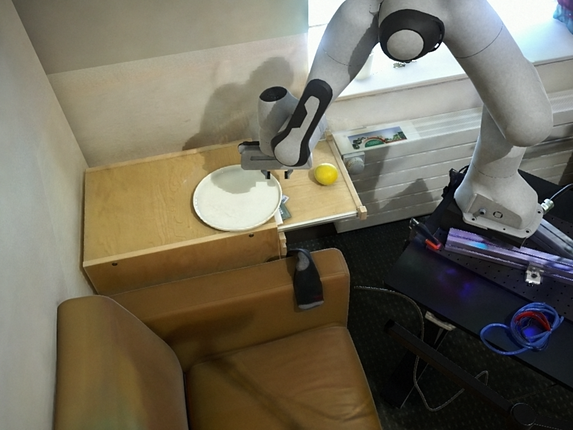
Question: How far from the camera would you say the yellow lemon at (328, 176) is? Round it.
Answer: 1.6 m

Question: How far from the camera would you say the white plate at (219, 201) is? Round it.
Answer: 1.6 m

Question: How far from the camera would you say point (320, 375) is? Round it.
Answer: 1.5 m

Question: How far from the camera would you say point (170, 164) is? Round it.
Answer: 1.7 m

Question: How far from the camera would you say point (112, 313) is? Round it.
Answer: 1.2 m

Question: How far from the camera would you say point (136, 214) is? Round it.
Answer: 1.6 m

